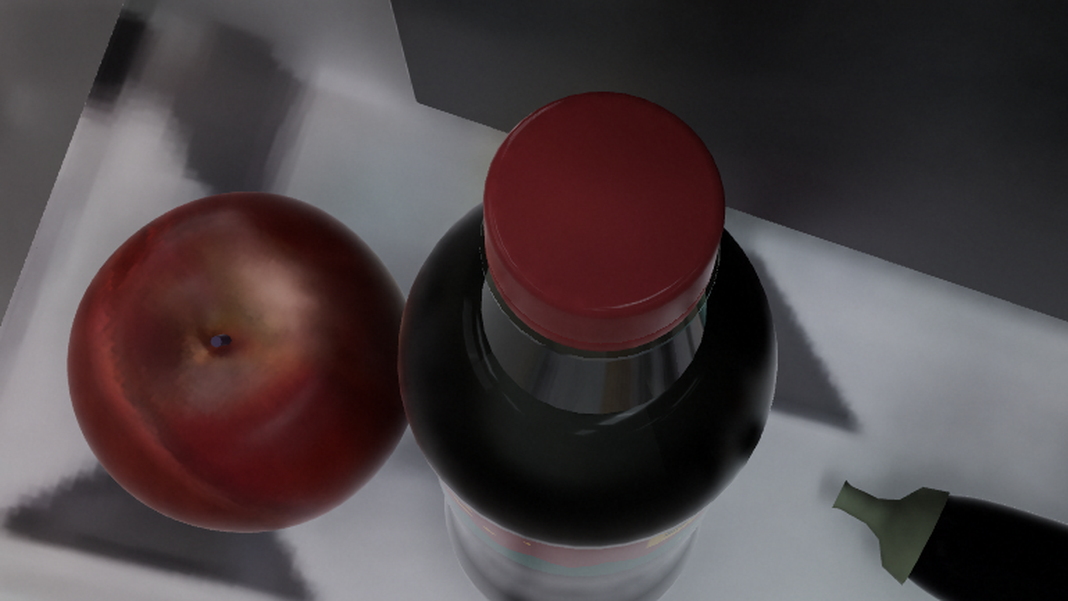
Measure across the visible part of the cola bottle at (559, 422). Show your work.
Actual span ≈ 5.8 cm
Opposite edges: (404, 405), (758, 444)
Apparent span = √((758 − 404)² + (444 − 405)²) = 356 px
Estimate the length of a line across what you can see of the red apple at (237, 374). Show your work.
Actual span ≈ 8.1 cm
Opposite edges: (235, 191), (239, 532)
Apparent span = √((239 − 235)² + (532 − 191)²) = 341 px
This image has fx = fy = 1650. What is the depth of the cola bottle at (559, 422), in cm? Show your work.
Depth = focal length × actual span / apparent span = 1650 × 5.8 / 356 = 26.9 cm
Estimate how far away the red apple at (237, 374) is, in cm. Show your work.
Depth = focal length × actual span / apparent span = 1650 × 8.1 / 341 = 39.2 cm
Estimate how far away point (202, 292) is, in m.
0.38
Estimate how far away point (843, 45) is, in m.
0.33
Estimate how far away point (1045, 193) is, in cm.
36.9
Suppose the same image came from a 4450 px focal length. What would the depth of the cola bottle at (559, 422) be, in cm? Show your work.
Depth = focal length × actual span / apparent span = 4450 × 5.8 / 356 = 72.5 cm
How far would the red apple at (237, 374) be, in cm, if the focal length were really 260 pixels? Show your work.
Depth = focal length × actual span / apparent span = 260 × 8.1 / 341 = 6.2 cm
